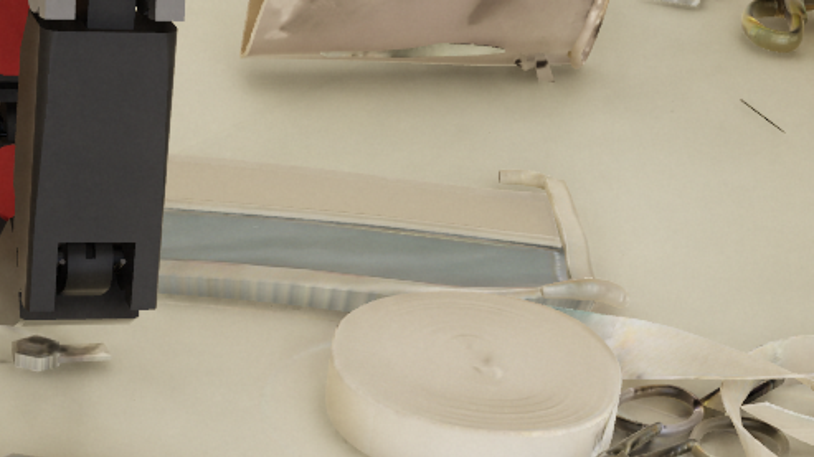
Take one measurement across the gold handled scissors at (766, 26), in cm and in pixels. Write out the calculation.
Real size ≈ 3.0 cm
Edge pixels: (741, 26), (803, 26)
Size in the image = 803 − 741 = 62 px
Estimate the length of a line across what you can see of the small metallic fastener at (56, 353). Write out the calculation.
Real size ≈ 3.3 cm
Edge pixels: (11, 353), (110, 353)
Size in the image = 110 − 11 = 99 px
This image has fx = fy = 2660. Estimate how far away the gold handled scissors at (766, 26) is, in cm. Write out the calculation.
Distance from the camera = focal length × real size / size in the image = 2660 × 3.0 / 62 = 128.7 cm
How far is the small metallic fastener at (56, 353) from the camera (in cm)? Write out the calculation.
Distance from the camera = focal length × real size / size in the image = 2660 × 3.3 / 99 = 88.7 cm
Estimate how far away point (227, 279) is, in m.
0.957
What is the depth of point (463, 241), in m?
1.020
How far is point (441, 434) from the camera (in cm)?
83.8
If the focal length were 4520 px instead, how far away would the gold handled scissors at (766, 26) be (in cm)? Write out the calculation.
Distance from the camera = focal length × real size / size in the image = 4520 × 3.0 / 62 = 218.7 cm
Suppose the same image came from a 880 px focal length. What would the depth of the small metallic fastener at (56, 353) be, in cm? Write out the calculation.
Distance from the camera = focal length × real size / size in the image = 880 × 3.3 / 99 = 29.3 cm
